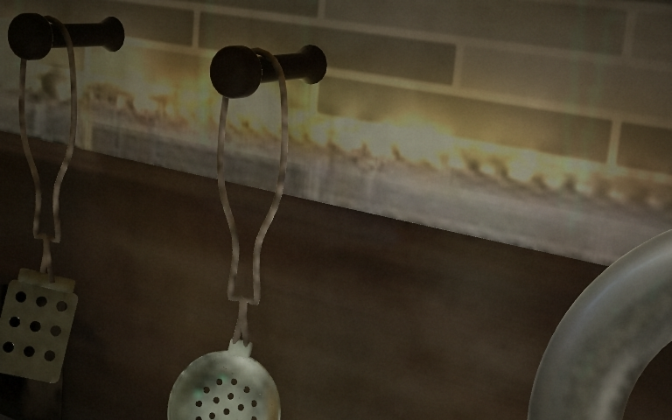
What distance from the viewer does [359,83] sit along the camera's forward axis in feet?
1.349

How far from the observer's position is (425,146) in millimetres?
400

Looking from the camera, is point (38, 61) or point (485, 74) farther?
point (38, 61)

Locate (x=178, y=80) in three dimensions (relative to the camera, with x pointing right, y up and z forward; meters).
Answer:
(-0.060, 0.050, 0.455)

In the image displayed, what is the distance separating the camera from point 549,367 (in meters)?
0.243

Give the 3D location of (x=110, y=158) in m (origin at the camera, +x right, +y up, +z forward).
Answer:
(-0.097, 0.022, 0.514)

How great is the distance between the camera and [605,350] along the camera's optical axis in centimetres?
23.6

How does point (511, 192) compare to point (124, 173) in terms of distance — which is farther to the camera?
point (124, 173)

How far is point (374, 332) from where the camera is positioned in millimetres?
451

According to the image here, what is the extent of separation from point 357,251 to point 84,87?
0.435 ft

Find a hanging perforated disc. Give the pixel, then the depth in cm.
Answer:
[240, 367], 41.8 cm

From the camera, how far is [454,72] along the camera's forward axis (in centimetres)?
39.0

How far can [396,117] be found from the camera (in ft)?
1.329

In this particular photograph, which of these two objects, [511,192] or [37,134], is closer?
[511,192]

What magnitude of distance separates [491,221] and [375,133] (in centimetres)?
5.2

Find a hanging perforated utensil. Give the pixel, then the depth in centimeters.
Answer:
[16,359], 45.9 centimeters

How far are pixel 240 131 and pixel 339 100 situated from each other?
46mm

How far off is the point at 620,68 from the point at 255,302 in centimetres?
14.6

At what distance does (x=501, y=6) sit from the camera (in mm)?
378
